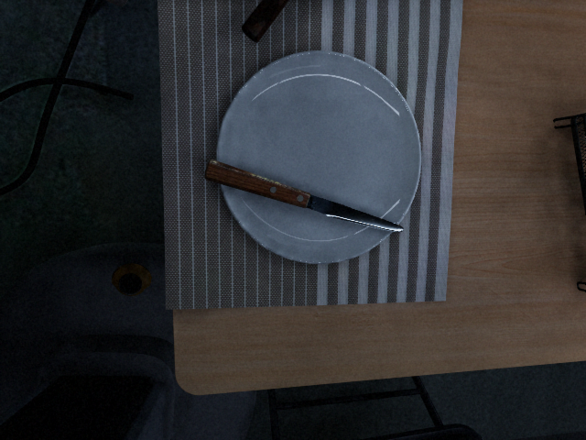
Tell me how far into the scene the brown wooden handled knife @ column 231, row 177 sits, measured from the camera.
293 mm
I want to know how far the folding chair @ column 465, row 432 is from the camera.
628 mm
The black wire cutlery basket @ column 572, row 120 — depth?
343 mm
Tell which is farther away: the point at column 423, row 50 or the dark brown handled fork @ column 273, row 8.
The point at column 423, row 50
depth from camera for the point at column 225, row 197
305 mm
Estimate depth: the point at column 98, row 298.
638 mm
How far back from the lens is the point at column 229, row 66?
311 mm
